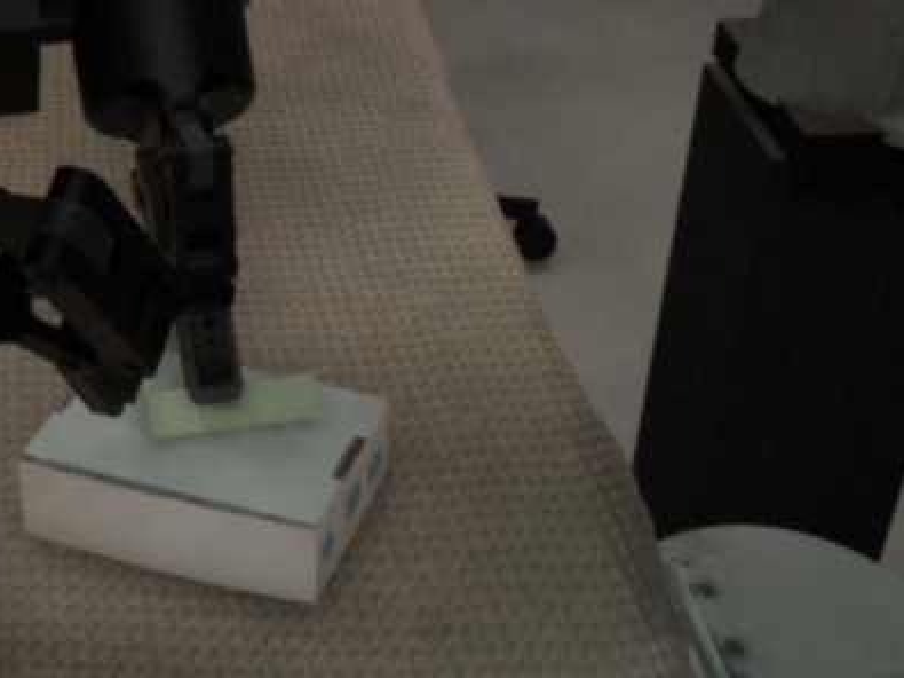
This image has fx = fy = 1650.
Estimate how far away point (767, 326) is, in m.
1.042
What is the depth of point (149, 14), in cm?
66.8
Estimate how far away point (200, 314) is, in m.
0.673
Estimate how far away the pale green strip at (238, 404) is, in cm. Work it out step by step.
Real span ≈ 7.2 cm
Endpoints: (144, 415), (315, 396)
Span in the image = √((315 - 144)² + (415 - 396)²) = 172 px
Depth = focal length × real span / span in the image = 1650 × 7.2 / 172 = 69.1 cm
